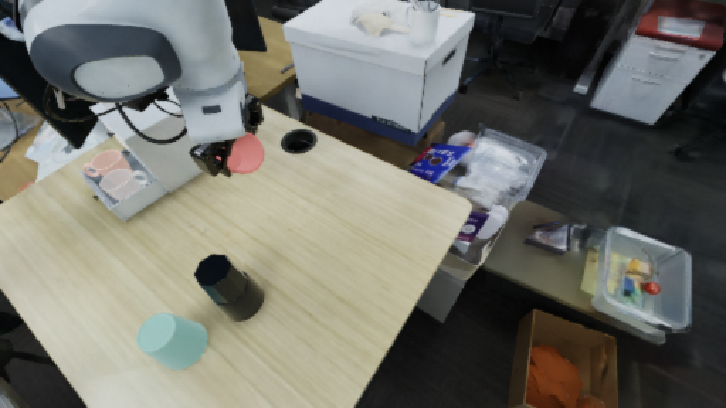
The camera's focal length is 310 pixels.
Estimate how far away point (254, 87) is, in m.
1.27
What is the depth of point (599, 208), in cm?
171.3
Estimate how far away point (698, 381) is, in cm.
122.3
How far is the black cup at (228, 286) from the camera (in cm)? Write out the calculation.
Physical span ≈ 6.1 cm
Edges: (214, 301), (243, 272)
Apparent span = √((243 − 214)² + (301 − 272)²) = 41 px
Depth = focal length × physical span / apparent span = 310 × 6.1 / 41 = 46.1 cm
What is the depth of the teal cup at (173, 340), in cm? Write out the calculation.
Physical span ≈ 10.2 cm
Edges: (141, 324), (201, 354)
Apparent span = √((201 − 141)² + (354 − 324)²) = 67 px
Depth = focal length × physical span / apparent span = 310 × 10.2 / 67 = 47.2 cm
